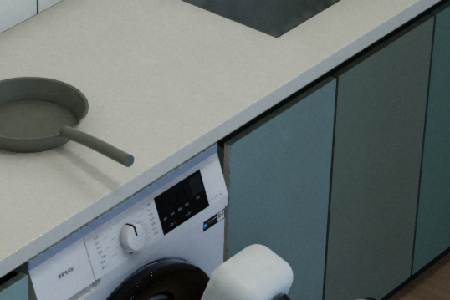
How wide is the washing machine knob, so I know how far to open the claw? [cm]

6 centimetres.

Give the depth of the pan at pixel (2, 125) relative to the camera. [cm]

443 centimetres.

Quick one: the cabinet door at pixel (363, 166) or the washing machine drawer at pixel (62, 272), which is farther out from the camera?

The cabinet door.

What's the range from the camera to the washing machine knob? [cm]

435 centimetres.

